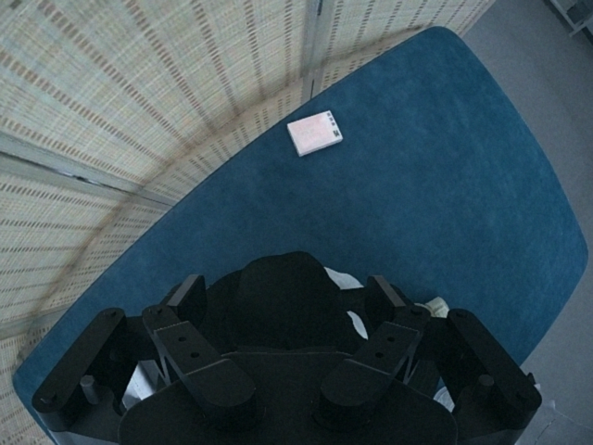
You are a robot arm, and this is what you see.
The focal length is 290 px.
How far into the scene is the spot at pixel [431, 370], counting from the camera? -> That's 211mm.
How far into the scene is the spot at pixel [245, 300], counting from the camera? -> That's 135mm.
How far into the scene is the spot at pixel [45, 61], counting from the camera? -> That's 193mm.
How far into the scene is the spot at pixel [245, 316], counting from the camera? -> That's 130mm.
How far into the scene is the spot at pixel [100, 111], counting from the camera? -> That's 332mm.
